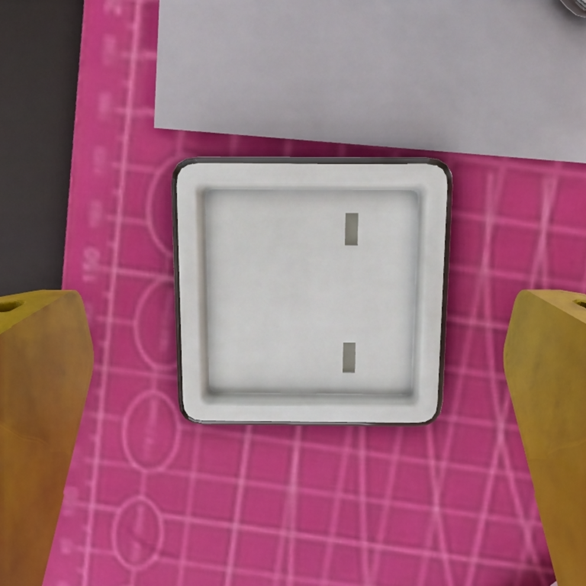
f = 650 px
Query: How far would I have to move to get from the white square tile at 303,333 to point 119,394 in a straight line?
Result: ~39 millimetres.
Query: Judging from the image, how far is point 419,431 from point 126,291?
Result: ~64 millimetres.
Query: the depth at the white square tile at 303,333?
Result: ~124 millimetres.
Query: Measure point 268,532 to point 210,280, straight line.
Result: ~55 millimetres.
Query: Distance, point 193,499 to point 178,81?
Result: ~83 millimetres.
Query: Less than 300 millimetres from the camera: is that where point 193,499 is? Reply YES or NO.
Result: YES.
Query: depth of point 210,280
Result: ~123 millimetres.
Query: What depth would a depth sensor at the camera report for point 268,532?
Result: ~136 millimetres.
